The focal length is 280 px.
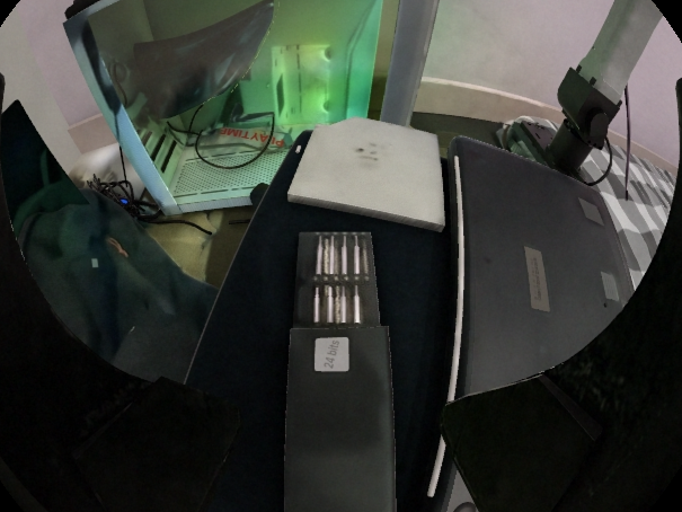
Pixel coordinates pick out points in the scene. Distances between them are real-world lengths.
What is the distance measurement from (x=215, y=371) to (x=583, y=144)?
1.611 ft

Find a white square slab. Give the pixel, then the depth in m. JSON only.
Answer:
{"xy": [364, 184], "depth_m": 0.214}

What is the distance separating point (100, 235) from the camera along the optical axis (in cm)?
28.8

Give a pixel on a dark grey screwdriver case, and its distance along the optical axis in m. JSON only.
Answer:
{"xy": [348, 332], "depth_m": 0.150}

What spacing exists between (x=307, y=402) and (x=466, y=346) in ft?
0.29

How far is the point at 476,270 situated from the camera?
0.523 ft

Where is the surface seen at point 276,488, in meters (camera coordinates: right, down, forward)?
(-0.035, 0.128, 0.113)

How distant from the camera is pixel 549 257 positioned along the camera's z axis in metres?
0.17

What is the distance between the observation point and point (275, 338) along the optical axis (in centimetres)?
15.9

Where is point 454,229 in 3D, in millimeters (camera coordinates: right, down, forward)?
(85, -20, 196)

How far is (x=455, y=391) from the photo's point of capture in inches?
5.03

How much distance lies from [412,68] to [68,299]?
49.3cm

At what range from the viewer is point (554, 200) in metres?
0.20

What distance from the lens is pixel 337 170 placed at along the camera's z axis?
221mm

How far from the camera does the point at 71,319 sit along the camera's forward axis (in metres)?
0.21

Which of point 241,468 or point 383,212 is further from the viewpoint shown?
point 383,212

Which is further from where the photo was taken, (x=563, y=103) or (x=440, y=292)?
(x=563, y=103)

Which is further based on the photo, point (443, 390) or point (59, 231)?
point (59, 231)

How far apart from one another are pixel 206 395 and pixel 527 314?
17.3cm
